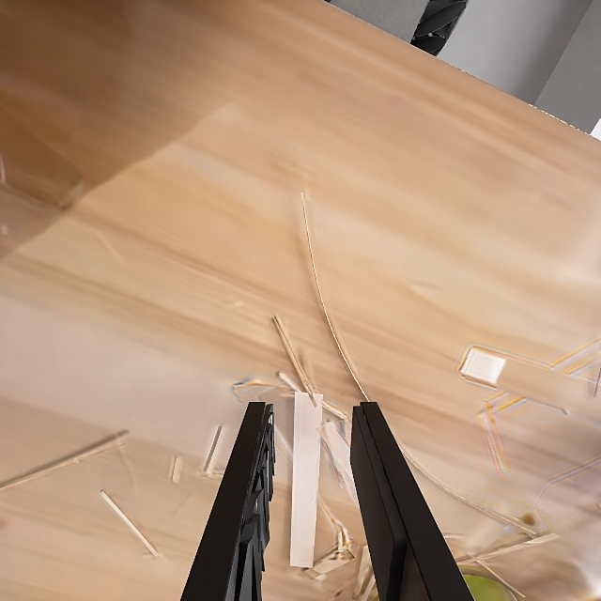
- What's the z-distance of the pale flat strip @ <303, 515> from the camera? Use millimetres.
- 135 millimetres
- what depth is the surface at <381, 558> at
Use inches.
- 2.5 inches
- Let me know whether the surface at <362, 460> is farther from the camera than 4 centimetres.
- yes
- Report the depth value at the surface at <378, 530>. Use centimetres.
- 6.7 centimetres
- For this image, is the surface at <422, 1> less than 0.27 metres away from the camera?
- no
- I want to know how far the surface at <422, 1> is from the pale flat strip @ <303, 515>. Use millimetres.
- 686 millimetres
